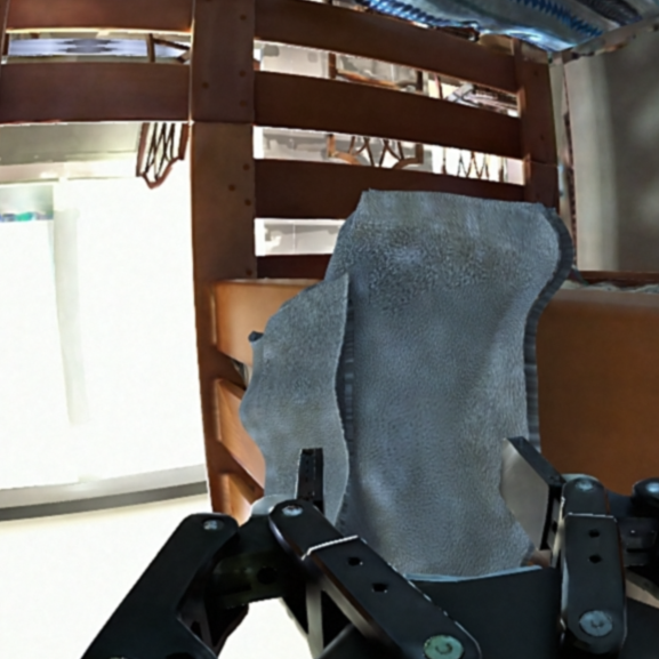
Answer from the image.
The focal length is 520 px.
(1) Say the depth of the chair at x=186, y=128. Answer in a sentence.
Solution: From the lens, the chair at x=186, y=128 is about 187.0 cm away.
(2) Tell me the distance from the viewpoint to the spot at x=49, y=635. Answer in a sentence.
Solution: The camera's distance to the spot at x=49, y=635 comes out to 146.6 cm.
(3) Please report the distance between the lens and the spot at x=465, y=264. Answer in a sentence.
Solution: The distance from the camera to the spot at x=465, y=264 is 32.6 cm.
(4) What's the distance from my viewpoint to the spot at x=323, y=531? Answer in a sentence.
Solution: The camera sees the spot at x=323, y=531 at a depth of 10.6 cm.
